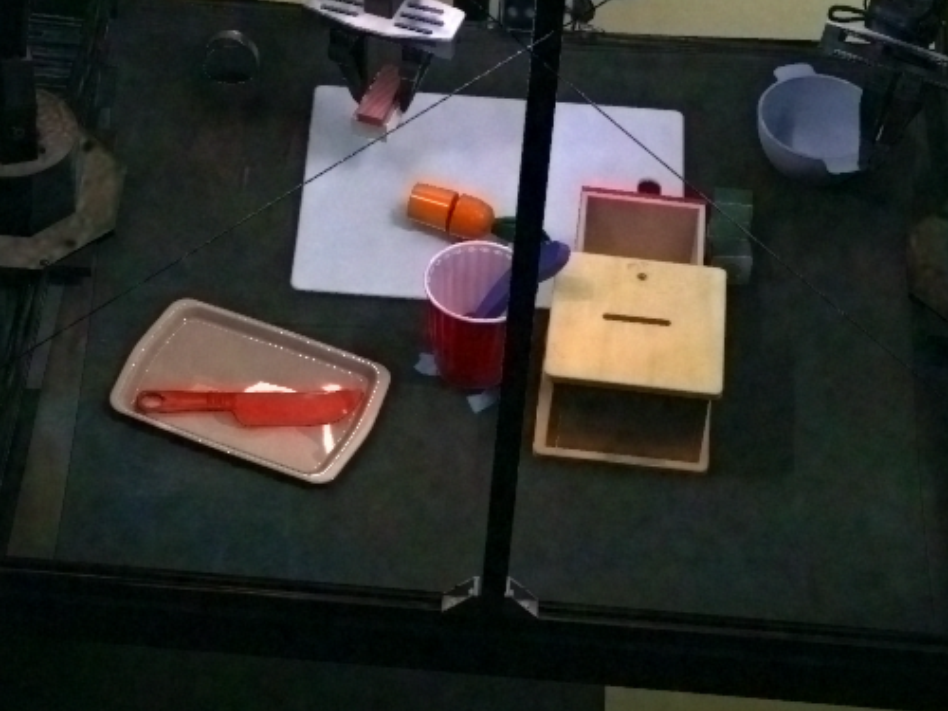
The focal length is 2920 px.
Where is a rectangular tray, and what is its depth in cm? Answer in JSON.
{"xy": [201, 349], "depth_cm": 263.4}
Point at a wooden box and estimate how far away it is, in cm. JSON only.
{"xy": [636, 273], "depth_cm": 257.7}
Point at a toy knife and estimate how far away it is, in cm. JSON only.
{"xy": [287, 416], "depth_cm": 257.3}
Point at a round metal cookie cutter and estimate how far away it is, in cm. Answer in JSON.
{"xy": [232, 99], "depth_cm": 287.1}
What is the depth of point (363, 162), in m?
2.821
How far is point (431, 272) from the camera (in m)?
2.575
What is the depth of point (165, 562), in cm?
245.5
